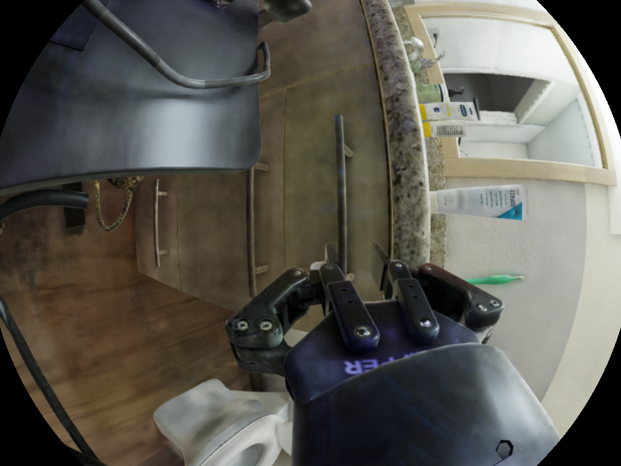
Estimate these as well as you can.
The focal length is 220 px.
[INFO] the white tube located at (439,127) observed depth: 39.6 cm
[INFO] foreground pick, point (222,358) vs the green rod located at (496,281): the green rod located at (496,281)
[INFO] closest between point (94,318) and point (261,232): point (261,232)
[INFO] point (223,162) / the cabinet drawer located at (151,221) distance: 54.1 cm
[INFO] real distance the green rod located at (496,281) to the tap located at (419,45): 77.6 cm
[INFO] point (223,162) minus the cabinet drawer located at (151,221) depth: -38.1 cm
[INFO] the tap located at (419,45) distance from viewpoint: 46.3 cm
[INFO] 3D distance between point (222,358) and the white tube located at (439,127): 126.9 cm
